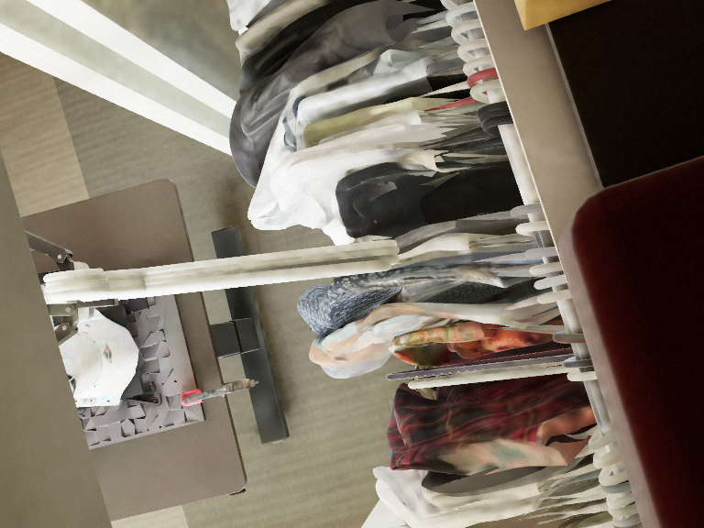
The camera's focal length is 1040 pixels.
Need the farther of point (434, 464) and point (602, 185) from the camera.
Answer:
point (434, 464)
Of the two, point (235, 299) and the long off-white bar at pixel (73, 284), which is closest to the camera?
Answer:
long off-white bar at pixel (73, 284)
Depth to point (674, 357), please. Report lengths in centimeters. Just the number.
Answer:
61.8
What's the depth of point (210, 83) in this frame (centimeters)? Just the number.
Answer:
135.0
